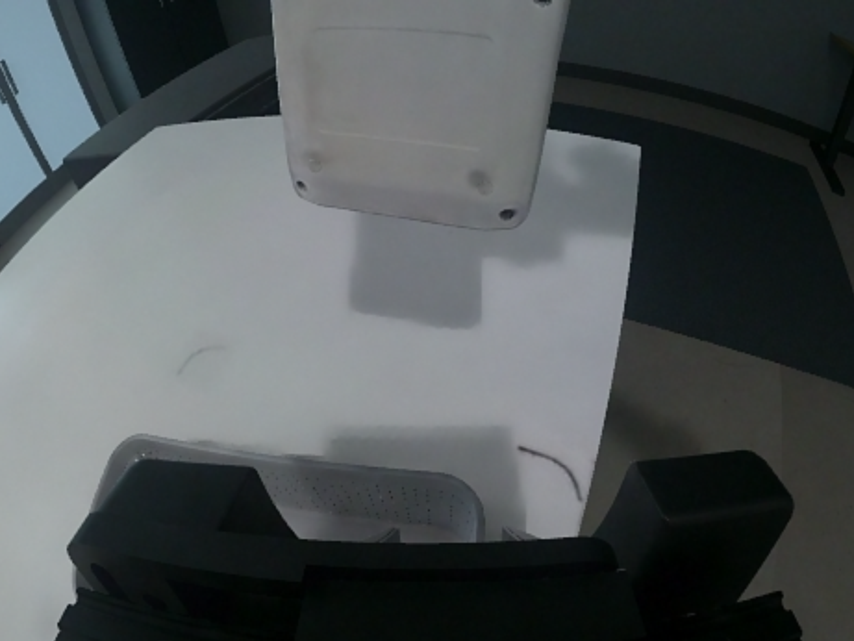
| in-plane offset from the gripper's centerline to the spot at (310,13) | left by 0.04 m; up by 0.17 m |
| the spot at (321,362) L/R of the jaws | left |
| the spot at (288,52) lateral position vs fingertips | left by 0.05 m |
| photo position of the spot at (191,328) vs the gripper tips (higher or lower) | higher |
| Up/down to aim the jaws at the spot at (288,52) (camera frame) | up |
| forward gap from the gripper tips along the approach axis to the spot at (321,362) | 0.15 m |
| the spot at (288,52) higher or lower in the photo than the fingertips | higher |
